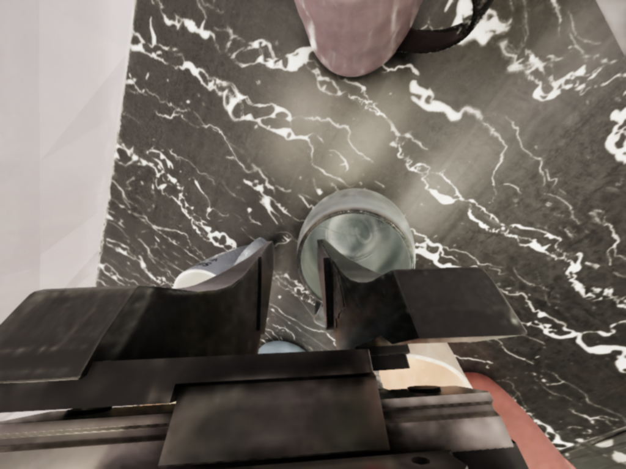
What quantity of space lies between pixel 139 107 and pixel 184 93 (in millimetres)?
67

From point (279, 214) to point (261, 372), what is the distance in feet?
0.66

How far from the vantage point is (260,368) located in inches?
1.04

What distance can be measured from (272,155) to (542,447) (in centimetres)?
36.5

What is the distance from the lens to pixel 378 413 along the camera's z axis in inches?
0.98

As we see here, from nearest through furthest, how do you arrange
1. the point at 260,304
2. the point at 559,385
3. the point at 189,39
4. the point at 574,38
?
the point at 260,304, the point at 574,38, the point at 189,39, the point at 559,385

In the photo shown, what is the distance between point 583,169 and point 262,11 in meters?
0.31

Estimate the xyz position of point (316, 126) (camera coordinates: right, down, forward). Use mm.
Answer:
(4, -108, 182)

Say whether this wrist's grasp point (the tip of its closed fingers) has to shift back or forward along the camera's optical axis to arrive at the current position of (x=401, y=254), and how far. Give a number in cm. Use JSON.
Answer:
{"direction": "forward", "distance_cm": 2.2}

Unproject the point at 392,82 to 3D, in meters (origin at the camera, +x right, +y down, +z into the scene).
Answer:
(0.070, -0.134, 0.160)

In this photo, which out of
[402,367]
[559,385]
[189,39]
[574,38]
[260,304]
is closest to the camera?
[402,367]

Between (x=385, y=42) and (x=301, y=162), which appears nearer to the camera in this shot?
(x=385, y=42)

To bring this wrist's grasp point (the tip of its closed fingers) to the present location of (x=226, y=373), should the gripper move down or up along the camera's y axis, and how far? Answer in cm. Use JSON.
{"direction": "down", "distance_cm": 1.8}

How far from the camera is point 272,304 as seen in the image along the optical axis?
0.26m

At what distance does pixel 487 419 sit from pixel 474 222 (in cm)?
20.4

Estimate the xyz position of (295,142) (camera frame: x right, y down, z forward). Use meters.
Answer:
(-0.018, -0.097, 0.191)

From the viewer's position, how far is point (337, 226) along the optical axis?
0.20 m

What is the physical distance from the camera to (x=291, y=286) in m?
0.25

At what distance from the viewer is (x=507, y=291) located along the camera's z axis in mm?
192

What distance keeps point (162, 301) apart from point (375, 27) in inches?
6.38

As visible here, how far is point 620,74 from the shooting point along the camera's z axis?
0.13 meters

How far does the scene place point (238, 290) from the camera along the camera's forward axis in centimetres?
7.9

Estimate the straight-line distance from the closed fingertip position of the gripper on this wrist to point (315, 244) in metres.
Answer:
0.06

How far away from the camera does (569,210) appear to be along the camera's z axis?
6.34 inches

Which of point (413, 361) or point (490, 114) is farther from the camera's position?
point (413, 361)

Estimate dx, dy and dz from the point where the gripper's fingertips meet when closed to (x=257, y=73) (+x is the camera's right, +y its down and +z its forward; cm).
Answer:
(-4.3, -16.0, 3.6)

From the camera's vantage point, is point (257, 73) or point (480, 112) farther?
point (257, 73)
